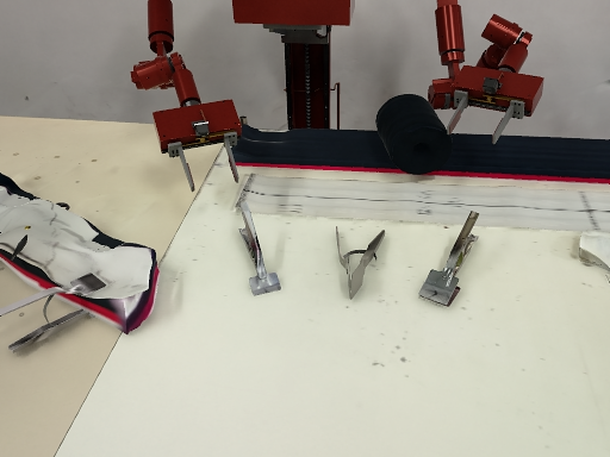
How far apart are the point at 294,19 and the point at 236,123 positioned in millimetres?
490

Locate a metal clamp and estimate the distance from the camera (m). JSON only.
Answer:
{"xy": [430, 289], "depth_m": 1.066}

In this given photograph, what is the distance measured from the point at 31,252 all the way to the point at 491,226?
2.843 ft

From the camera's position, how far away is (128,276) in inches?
40.69

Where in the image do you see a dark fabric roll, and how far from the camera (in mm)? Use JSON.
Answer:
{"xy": [428, 146], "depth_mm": 1331}

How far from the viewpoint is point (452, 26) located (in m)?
1.557

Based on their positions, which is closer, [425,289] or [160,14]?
[425,289]

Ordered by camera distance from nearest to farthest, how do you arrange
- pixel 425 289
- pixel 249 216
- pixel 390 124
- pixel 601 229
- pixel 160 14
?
pixel 425 289
pixel 249 216
pixel 601 229
pixel 390 124
pixel 160 14

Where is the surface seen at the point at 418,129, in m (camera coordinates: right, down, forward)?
(0.236, -0.206, 1.283)

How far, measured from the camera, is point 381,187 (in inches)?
53.89

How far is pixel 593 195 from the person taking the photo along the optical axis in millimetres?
1320

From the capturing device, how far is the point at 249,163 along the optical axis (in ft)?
4.768

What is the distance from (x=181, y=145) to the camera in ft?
3.956

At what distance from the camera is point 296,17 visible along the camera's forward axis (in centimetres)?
158.5

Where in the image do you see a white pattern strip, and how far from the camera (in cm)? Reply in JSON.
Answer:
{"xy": [493, 199], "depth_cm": 131.9}

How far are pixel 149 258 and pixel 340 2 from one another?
33.83 inches

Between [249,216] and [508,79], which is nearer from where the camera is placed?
[249,216]

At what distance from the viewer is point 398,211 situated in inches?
50.58

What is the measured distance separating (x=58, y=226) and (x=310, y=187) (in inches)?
20.74

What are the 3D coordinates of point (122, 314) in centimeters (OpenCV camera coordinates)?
(-29.3, 13.9, 99.4)
